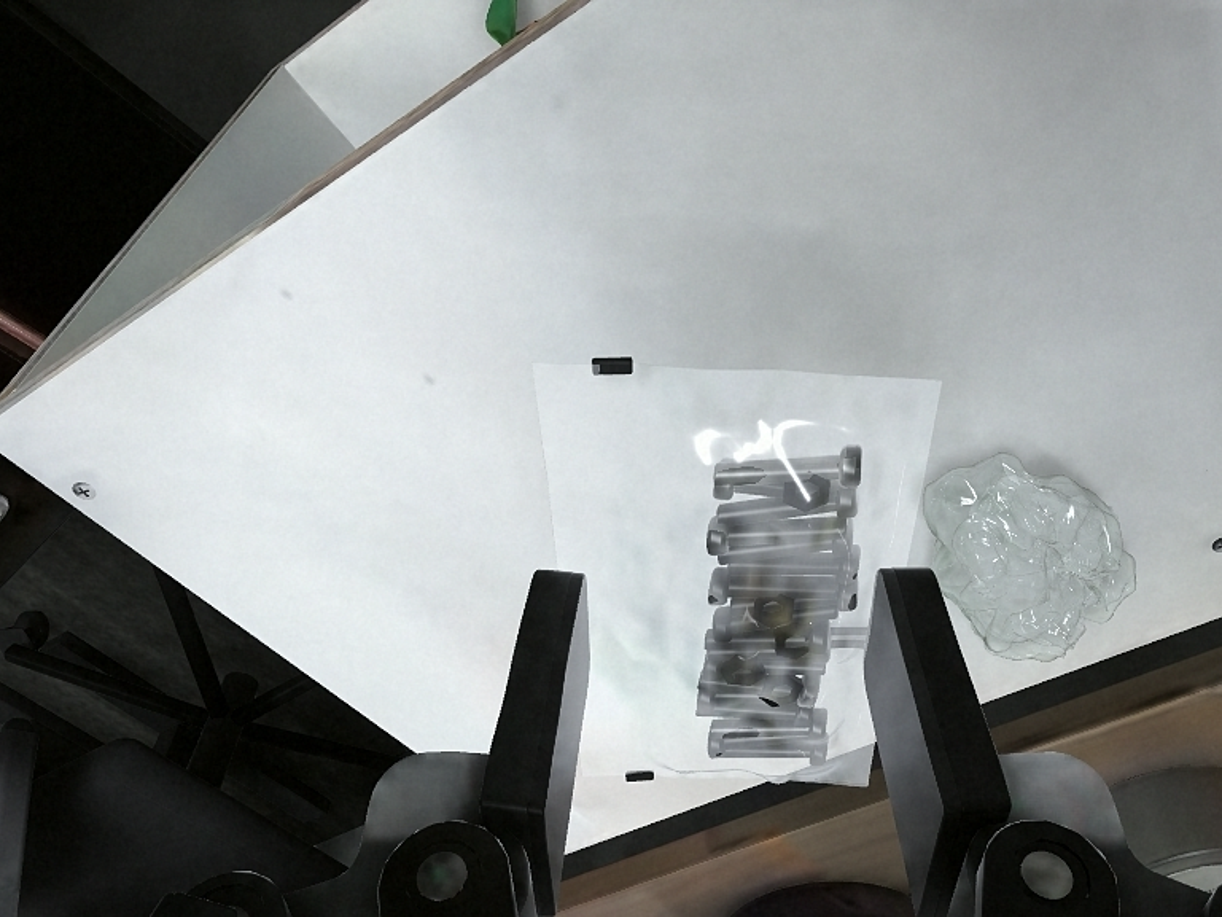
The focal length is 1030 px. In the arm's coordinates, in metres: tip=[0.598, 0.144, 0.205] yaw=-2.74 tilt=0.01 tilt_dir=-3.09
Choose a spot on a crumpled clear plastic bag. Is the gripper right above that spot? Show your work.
Crumpled clear plastic bag: pixel (1007, 534)
Where the gripper would land: (698, 147)
Offset right in the image ≈ 0.097 m
Offset up in the image ≈ -0.114 m
Image right, in the arm's axes = (cos(yaw), sin(yaw)) = (cos(-2.74), sin(-2.74)) = (-0.920, -0.391)
Image up, in the arm's axes = (-sin(yaw), cos(yaw)) = (0.391, -0.920)
Move = offset right * image right + offset up * image up = 0.097 * (-0.920, -0.391) + (-0.114) * (0.391, -0.920) = (-0.134, 0.067) m
Target = tip + move = (0.598, 0.144) + (-0.134, 0.067) = (0.464, 0.211) m
Length of the move = sqrt((-0.134)^2 + 0.067^2) = 0.150 m
Lined up (within 0.02 m)? 0.150 >= 0.02, so no
